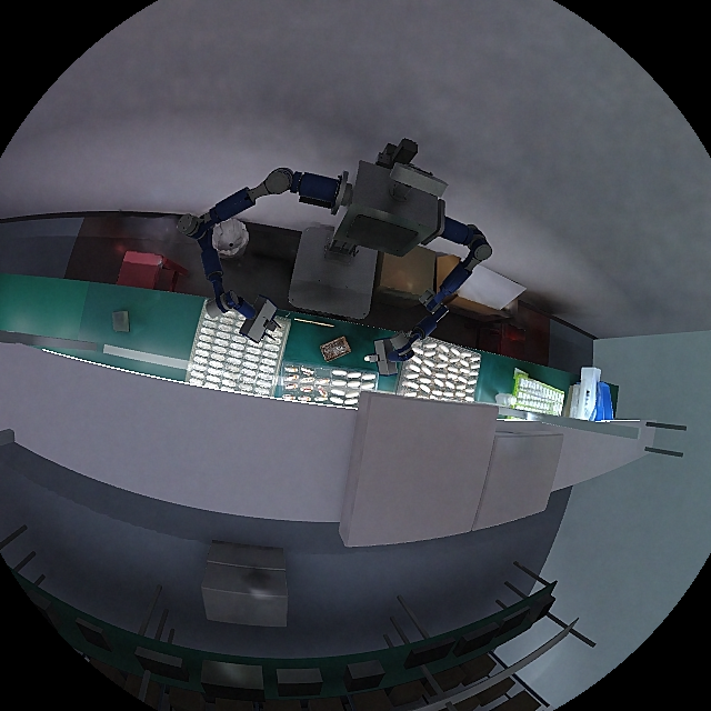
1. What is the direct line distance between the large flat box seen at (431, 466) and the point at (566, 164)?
Roughly 4 feet
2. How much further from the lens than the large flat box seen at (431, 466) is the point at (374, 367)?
Roughly 2 feet
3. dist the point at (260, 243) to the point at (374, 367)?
Roughly 4 feet
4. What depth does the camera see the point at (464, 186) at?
Roughly 4 feet
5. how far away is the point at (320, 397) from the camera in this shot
Roughly 4 feet
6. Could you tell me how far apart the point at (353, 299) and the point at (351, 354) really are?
Roughly 2 feet
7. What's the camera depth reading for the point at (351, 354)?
Roughly 4 feet
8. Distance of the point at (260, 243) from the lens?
Roughly 6 feet
